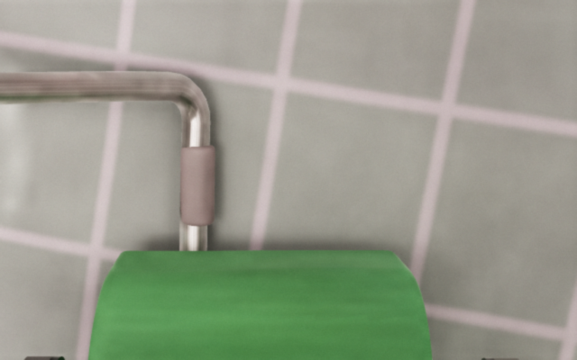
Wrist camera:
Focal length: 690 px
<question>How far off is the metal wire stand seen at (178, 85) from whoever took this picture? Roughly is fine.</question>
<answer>Looks like 15 cm.</answer>
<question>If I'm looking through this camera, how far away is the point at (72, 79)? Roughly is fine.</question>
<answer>13 cm from the camera.</answer>
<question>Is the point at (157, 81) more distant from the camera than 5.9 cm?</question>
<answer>Yes</answer>
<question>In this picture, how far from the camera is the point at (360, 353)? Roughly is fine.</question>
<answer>Depth: 13 cm.</answer>
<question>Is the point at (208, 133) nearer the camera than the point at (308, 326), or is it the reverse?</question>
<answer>That would be the point at (308, 326).</answer>
